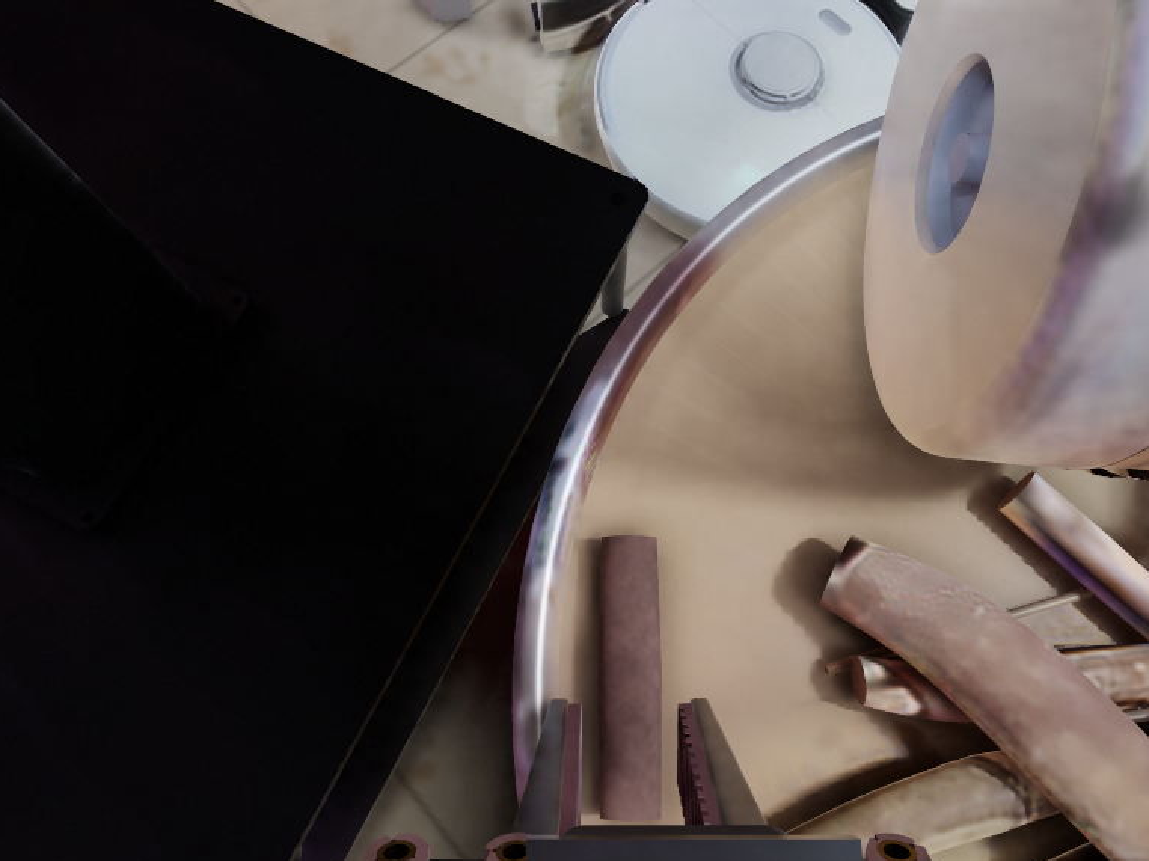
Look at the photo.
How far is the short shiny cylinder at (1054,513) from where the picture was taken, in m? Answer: Somewhere near 0.237 metres.
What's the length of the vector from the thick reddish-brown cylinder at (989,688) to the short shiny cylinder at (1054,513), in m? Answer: approx 0.060 metres
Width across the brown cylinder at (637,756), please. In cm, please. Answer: Around 1.7 centimetres, I'd say.
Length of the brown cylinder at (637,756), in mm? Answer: About 74 millimetres, I think.
